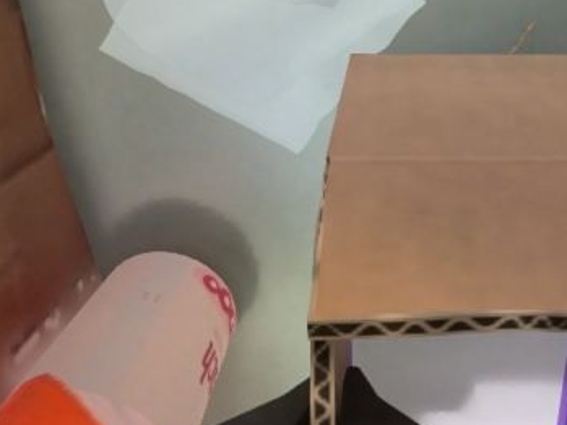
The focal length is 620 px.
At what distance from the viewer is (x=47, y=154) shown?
366 millimetres

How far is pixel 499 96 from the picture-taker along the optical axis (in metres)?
0.179

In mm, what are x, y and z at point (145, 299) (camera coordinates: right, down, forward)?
(-69, 45, 336)

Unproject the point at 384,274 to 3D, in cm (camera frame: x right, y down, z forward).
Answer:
(1.6, 1.0, 9.4)

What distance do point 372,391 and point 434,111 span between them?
7.9 cm

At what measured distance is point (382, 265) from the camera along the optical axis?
0.317 feet

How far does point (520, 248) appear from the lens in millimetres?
98

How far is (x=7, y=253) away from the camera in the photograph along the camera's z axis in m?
0.324

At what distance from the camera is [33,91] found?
1.161 feet

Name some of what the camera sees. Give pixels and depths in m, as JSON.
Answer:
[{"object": "brown box", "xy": [475, 211], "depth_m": 0.109}]

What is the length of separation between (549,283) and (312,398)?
0.040 metres

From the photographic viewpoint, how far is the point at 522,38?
0.997 feet

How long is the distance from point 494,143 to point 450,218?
3.7 centimetres

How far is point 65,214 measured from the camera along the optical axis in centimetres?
37.6
